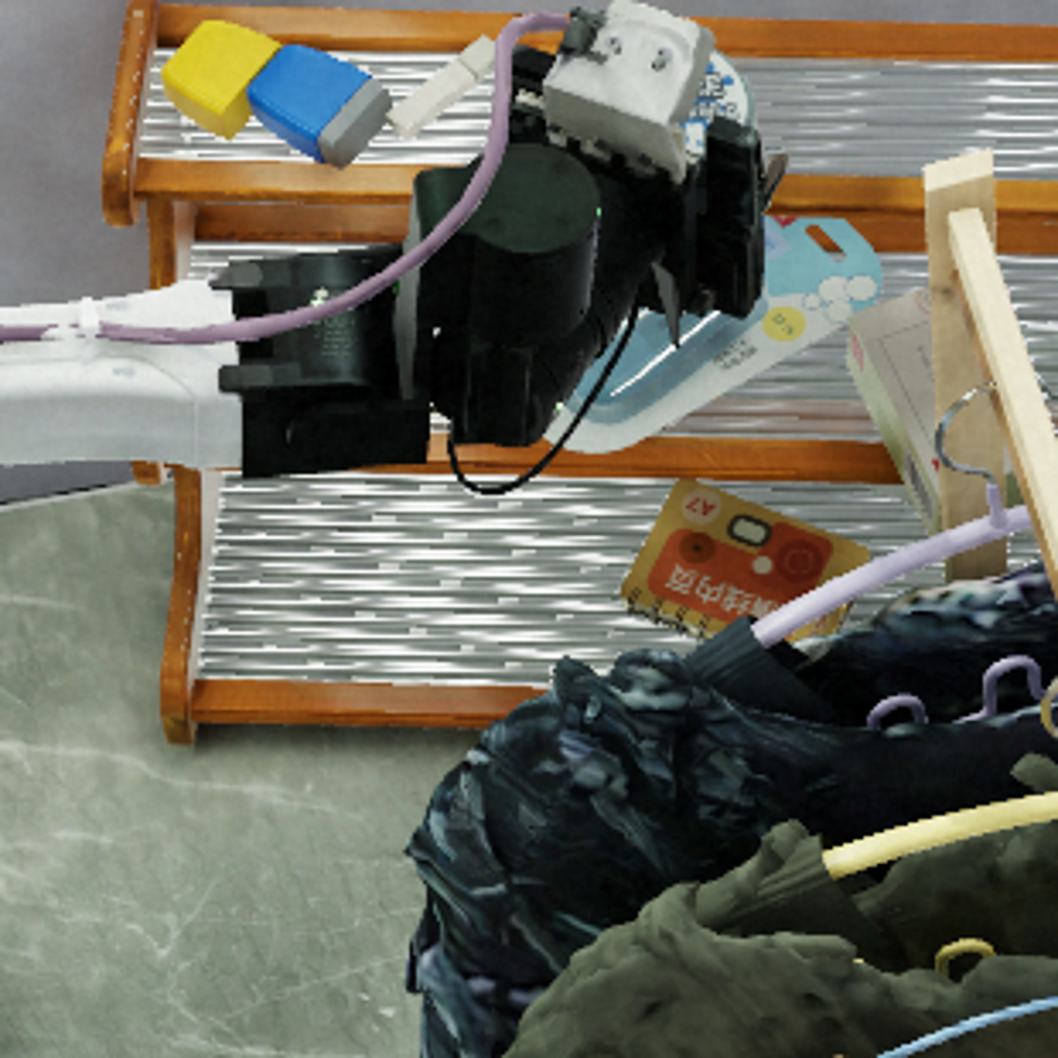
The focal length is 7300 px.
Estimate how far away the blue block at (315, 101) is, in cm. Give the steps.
Real size: about 5.4 cm
Edges: (266, 68), (371, 138)
Apparent size = sqrt((371 - 266)^2 + (138 - 68)^2) = 126 px
Depth = focal length * real size / apparent size = 7300 * 5.4 / 126 = 312.9 cm
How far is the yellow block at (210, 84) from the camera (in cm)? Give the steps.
Real size: about 4.6 cm
Edges: (192, 122), (239, 27)
Apparent size = sqrt((239 - 192)^2 + (122 - 27)^2) = 106 px
Depth = focal length * real size / apparent size = 7300 * 4.6 / 106 = 316.8 cm
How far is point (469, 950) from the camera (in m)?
2.81
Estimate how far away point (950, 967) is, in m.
2.79
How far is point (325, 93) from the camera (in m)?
3.09
